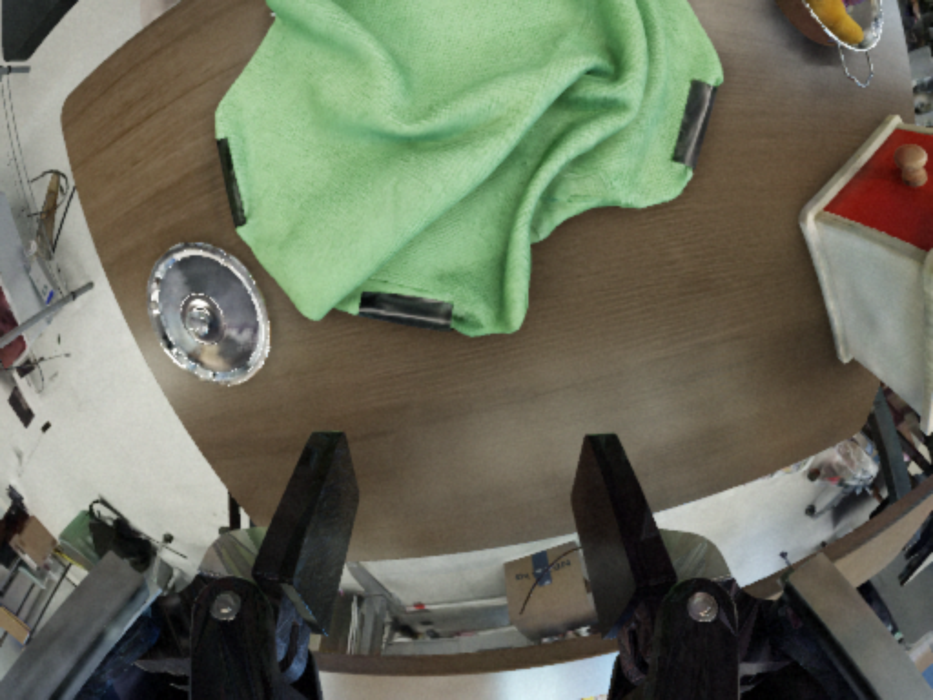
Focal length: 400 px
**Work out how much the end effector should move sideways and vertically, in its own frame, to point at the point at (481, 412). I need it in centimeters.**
Right by 1.0 cm, down by 8.7 cm.

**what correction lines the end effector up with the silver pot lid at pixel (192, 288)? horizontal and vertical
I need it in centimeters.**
Left by 16.5 cm, up by 0.2 cm.

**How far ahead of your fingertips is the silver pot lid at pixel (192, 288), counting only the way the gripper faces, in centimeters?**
Approx. 13.0 cm.

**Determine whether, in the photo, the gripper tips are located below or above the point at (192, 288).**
Below.

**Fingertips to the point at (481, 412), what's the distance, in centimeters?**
Approx. 16.2 cm.

